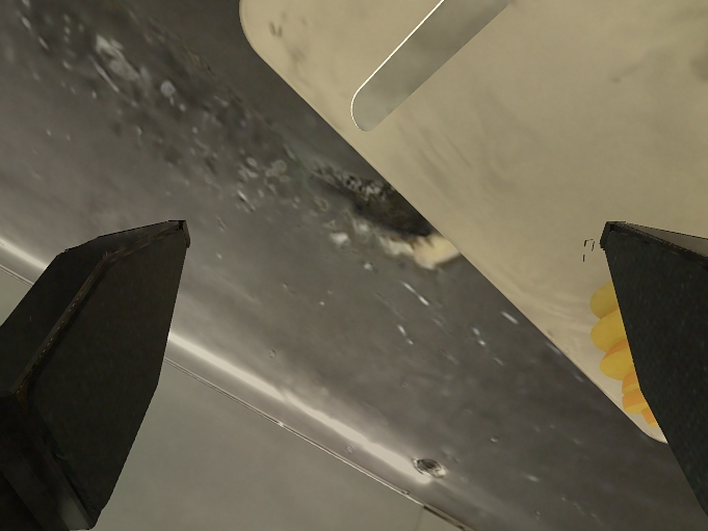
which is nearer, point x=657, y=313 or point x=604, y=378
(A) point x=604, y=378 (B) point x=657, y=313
B
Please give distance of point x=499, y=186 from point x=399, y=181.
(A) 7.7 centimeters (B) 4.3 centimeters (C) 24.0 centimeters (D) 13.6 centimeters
B
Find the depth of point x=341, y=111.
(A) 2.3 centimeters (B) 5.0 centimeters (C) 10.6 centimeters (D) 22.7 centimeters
D
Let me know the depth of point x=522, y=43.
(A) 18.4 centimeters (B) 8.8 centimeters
A
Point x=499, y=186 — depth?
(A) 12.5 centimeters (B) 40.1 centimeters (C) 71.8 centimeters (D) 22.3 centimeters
D
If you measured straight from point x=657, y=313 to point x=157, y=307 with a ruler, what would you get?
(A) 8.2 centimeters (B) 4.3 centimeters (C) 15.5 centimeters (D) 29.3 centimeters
A
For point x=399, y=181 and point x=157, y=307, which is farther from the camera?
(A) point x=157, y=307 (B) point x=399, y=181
B
